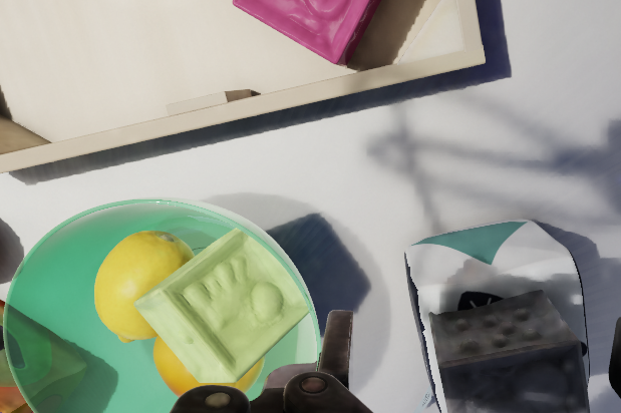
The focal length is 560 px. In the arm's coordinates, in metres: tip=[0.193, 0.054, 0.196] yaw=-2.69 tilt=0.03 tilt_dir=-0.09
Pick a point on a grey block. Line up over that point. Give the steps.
Grey block: at (495, 353)
Where the gripper would land: (433, 206)
Error right in the image ≈ 0.015 m
Error up in the image ≈ -0.027 m
Image right, in the arm's axes = (cos(yaw), sin(yaw)) = (cos(-2.69), sin(-2.69)) = (-0.900, -0.436)
Image up, in the arm's axes = (-sin(yaw), cos(yaw)) = (0.436, -0.900)
Move = error right · image right + error up · image up = 0.015 · (-0.900, -0.436) + (-0.027) · (0.436, -0.900) = (-0.025, 0.018) m
Target = tip + move = (0.193, 0.054) + (-0.025, 0.018) = (0.168, 0.072) m
Distance to move = √((-0.025)² + 0.018²) = 0.031 m
Lined up before moving (within 0.02 m)? 0.031 ≥ 0.02, so no
